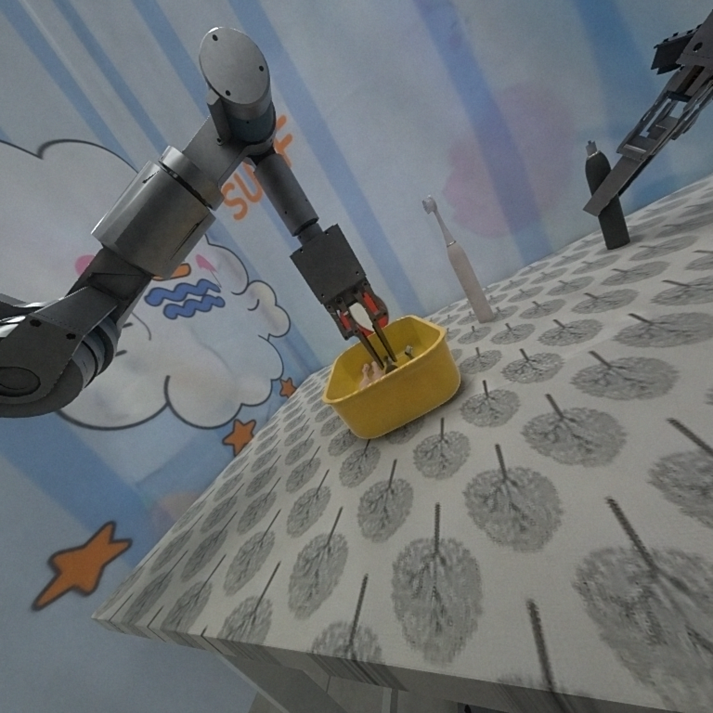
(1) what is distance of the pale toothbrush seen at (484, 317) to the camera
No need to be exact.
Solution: approximately 38 cm
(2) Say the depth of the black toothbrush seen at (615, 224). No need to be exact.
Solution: approximately 34 cm
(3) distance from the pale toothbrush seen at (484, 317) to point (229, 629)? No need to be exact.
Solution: approximately 44 cm
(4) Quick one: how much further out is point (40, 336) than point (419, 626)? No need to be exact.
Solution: approximately 5 cm
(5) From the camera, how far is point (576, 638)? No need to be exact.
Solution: approximately 9 cm
